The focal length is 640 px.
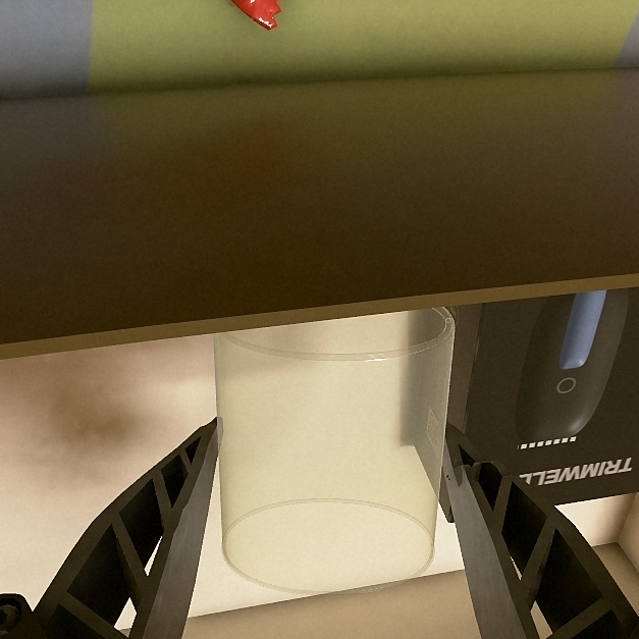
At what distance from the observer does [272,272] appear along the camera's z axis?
3.35 inches

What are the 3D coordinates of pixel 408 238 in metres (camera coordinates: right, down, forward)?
(0.013, -0.012, 0.093)

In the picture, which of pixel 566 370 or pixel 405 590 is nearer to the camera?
pixel 566 370

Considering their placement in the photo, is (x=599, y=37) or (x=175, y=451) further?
(x=599, y=37)

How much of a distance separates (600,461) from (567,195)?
15.2 centimetres

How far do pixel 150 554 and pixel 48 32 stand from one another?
129 mm

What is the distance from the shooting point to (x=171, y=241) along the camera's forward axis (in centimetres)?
9.4

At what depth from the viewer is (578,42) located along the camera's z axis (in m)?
0.187

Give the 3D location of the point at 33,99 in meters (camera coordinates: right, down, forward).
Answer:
(-0.074, -0.057, 0.165)

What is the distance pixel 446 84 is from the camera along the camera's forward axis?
174mm

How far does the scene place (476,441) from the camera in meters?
0.209

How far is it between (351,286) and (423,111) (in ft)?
0.280

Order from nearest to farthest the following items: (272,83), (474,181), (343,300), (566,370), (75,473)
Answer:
(343,300) → (474,181) → (272,83) → (566,370) → (75,473)

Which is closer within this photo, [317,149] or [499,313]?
[317,149]

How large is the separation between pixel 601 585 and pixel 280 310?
0.072 meters

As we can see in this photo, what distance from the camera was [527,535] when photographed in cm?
12.4

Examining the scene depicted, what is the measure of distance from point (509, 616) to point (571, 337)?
0.108 m

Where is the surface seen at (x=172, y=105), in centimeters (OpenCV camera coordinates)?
(-3.6, -5.3, 15.7)

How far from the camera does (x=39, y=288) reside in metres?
0.083

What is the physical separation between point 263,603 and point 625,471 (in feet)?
0.582

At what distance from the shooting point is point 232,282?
0.272 feet

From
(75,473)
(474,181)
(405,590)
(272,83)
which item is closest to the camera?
(474,181)

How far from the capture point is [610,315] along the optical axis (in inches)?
7.48
